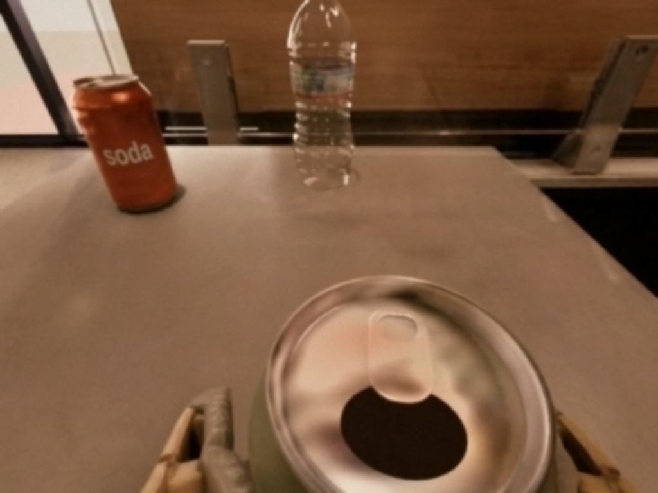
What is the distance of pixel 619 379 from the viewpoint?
19.5 centimetres

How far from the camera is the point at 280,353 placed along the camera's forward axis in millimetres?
70

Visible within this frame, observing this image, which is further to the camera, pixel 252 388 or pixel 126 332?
pixel 126 332

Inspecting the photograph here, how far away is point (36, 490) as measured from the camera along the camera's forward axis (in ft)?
0.500

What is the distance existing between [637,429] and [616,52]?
51.6 centimetres

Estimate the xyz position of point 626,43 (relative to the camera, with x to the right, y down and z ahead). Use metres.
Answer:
(0.399, -0.272, 0.447)

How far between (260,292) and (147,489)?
184 mm

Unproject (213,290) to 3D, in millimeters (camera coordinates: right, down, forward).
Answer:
(-89, 34, 256)

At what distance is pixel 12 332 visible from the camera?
22.5 cm

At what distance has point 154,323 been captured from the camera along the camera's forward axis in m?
0.231

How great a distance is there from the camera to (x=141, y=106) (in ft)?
0.989

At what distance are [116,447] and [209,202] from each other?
250mm

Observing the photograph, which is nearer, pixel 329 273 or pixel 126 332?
pixel 126 332

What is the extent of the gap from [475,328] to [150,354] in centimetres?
20.3

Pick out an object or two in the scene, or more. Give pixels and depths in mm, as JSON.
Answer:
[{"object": "red soda can", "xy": [127, 156], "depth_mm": 310}, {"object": "clear plastic water bottle", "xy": [319, 101], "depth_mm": 324}]

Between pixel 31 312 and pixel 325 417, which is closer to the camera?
pixel 325 417

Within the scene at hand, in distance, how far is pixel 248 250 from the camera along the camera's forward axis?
29.6cm

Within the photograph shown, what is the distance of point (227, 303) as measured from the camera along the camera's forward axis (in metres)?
0.245
